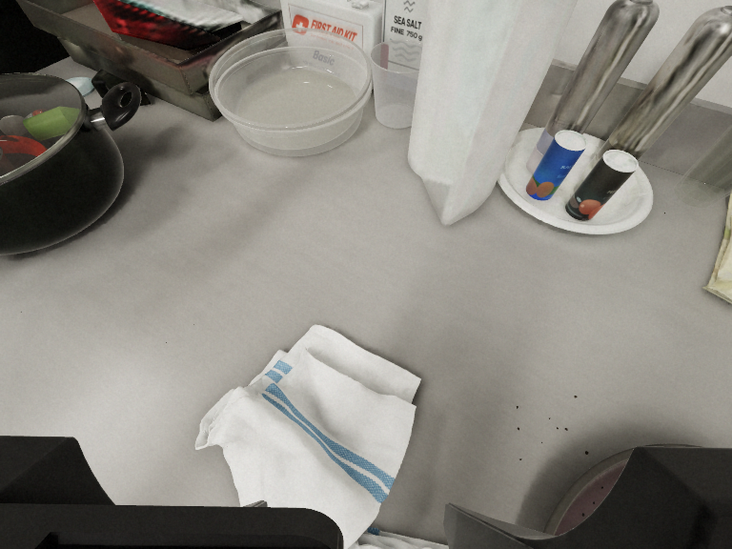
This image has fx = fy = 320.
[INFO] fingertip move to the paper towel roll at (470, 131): 11 cm to the right / 19 cm up / 25 cm forward
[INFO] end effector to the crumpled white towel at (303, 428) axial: 12 cm
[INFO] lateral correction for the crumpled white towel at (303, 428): Left
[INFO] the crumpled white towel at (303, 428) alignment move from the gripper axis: 5 cm to the left / 5 cm down
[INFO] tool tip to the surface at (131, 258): 44 cm
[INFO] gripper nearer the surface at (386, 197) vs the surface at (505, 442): The surface at (505, 442)
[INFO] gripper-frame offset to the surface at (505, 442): 14 cm to the right / 11 cm down / 16 cm forward
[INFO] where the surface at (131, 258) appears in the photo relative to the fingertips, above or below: Above
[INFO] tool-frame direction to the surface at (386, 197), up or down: Up
